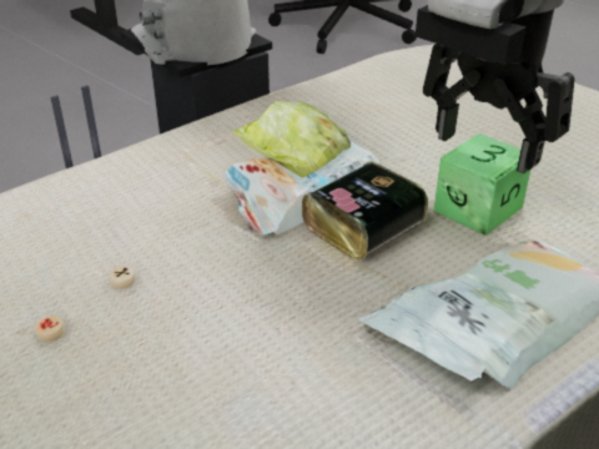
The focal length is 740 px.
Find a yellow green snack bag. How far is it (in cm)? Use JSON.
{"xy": [297, 142], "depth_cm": 80.3}
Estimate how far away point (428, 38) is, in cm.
65.2
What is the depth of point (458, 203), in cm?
76.8
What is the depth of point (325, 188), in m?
0.76
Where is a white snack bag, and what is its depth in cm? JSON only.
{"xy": [454, 326], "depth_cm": 62.0}
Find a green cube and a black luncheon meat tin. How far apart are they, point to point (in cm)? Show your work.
Green cube: pixel (486, 201), depth ~ 74.1 cm
Black luncheon meat tin: pixel (378, 196), depth ~ 74.4 cm
Gap across the image ~ 10.7 cm
Depth gap = 74.4 - 74.1 = 0.3 cm
Distance = sqrt(gap across the image**2 + depth gap**2) = sqrt(10.7**2 + 0.3**2) = 10.7 cm
